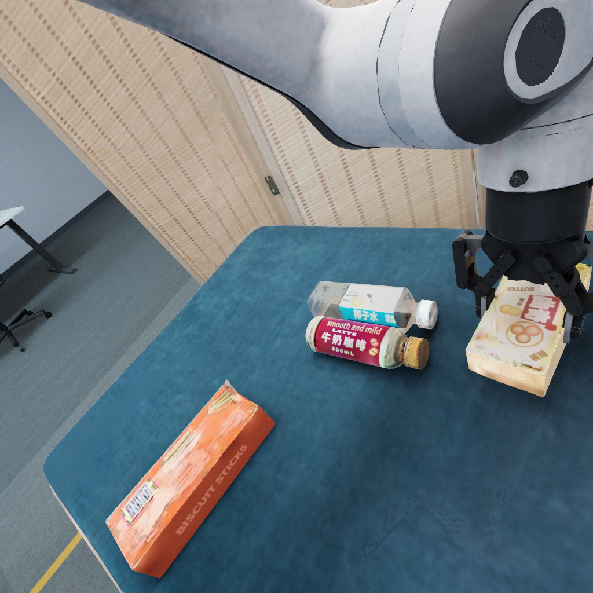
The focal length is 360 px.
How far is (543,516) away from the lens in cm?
32.4

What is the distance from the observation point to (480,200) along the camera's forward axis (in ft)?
2.862

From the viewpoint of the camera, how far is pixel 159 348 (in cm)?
75.6

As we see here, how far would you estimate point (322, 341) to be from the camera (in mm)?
521

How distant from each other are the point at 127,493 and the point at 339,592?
347mm

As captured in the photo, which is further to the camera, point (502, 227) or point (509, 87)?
point (502, 227)

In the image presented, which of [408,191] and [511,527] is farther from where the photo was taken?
[408,191]

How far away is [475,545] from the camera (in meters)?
0.329

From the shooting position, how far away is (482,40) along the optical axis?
0.556 ft

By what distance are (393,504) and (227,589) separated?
0.670 feet

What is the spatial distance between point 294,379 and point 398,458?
0.195 m

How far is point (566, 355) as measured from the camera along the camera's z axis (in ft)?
1.352

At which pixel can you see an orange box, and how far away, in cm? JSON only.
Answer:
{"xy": [165, 507], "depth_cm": 42.9}

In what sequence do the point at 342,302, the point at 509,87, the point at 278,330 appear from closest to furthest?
the point at 509,87
the point at 342,302
the point at 278,330

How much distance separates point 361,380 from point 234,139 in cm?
67.0

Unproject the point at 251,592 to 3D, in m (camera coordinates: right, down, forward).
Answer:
(-0.048, 0.314, 0.376)

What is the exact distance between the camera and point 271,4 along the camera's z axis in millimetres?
223

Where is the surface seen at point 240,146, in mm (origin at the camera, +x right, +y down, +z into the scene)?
(-140, -373, 881)
